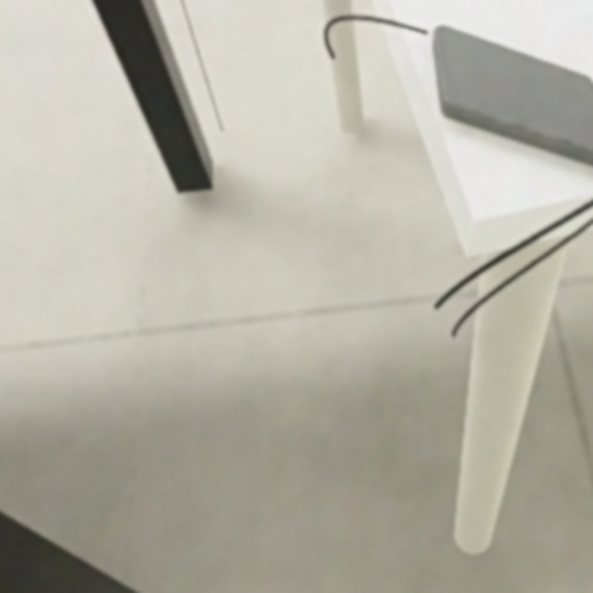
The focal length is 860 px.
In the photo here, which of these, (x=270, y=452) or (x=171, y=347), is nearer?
(x=270, y=452)

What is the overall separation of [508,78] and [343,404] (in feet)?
2.455

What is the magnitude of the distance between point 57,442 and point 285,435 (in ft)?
0.866

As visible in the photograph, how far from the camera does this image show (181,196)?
3.862 ft

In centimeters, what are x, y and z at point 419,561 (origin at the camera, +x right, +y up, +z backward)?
(12.9, -27.0, -93.2)

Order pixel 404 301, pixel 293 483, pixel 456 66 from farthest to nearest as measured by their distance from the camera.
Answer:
pixel 404 301 → pixel 293 483 → pixel 456 66

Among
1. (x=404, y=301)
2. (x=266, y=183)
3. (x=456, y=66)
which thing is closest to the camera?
(x=456, y=66)

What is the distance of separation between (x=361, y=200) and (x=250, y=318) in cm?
21.5

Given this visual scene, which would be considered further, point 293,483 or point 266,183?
point 266,183

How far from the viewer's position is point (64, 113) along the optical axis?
127.1 cm

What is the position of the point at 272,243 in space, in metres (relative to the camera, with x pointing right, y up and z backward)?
(-0.031, 0.071, -1.126)

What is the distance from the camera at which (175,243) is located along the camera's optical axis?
3.757ft

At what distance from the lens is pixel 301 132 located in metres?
1.200

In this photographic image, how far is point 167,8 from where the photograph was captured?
4.415 feet

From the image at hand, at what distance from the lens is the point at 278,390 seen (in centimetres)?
103.5

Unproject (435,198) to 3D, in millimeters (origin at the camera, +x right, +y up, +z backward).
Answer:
(183, 130, -1123)

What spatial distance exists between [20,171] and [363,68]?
0.511 metres

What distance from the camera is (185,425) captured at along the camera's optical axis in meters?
1.033

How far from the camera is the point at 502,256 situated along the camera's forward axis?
29.0 cm

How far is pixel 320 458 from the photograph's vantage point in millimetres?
993

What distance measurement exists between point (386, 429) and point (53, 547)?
0.520 meters

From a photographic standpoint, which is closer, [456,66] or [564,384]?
[456,66]

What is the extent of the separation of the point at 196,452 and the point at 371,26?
67.8cm
